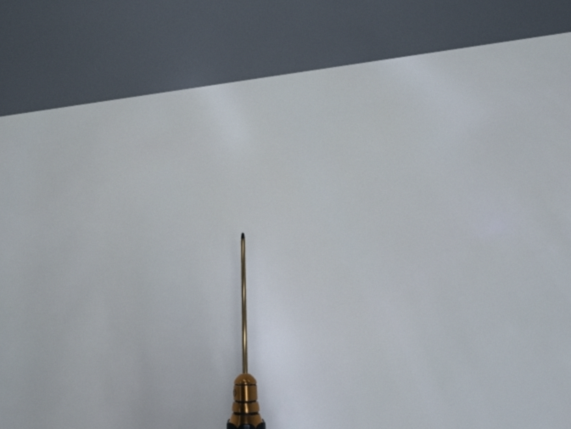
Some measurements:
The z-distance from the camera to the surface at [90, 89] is 1.29 m.
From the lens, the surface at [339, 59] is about 1.67 m away.
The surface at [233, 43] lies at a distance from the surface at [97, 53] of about 0.76 m.
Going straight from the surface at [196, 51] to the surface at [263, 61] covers 0.38 m.
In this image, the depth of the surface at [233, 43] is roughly 1.63 m.
